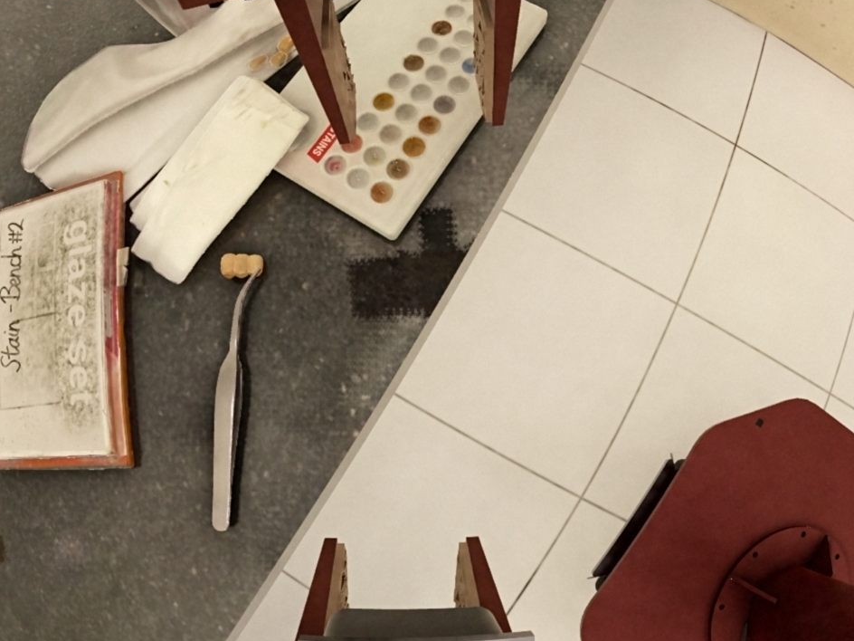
Q1. With 0.05 m more along my pointing direction, would I still be short of the metal tweezers @ (x=229, y=414)? Return a boolean.
A1. True

Q2. From the tips of the fingers, how far is it to the white tissue @ (x=113, y=81)?
A2. 0.283 m.

Q3. In its own camera frame, must the tool tip rise or drop to point straight at the folded white paper towel @ (x=255, y=147)?
A3. Up.

